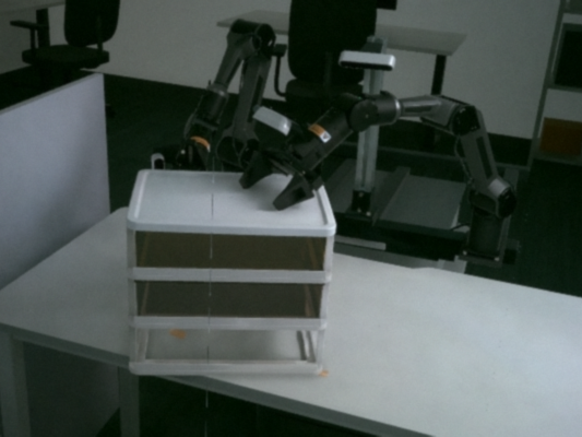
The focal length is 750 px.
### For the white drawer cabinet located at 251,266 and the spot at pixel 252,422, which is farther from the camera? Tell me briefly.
Farther: the spot at pixel 252,422

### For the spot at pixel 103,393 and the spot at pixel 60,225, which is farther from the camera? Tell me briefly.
Farther: the spot at pixel 103,393

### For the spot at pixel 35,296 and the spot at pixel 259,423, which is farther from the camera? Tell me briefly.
Farther: the spot at pixel 259,423

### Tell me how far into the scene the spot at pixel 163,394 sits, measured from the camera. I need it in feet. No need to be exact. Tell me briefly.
The camera is 8 feet from the spot at pixel 163,394.

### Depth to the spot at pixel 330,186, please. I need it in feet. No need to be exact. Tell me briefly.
The camera is 7 feet from the spot at pixel 330,186.

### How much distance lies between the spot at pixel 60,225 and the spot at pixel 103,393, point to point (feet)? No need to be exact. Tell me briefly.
It comes to 2 feet.

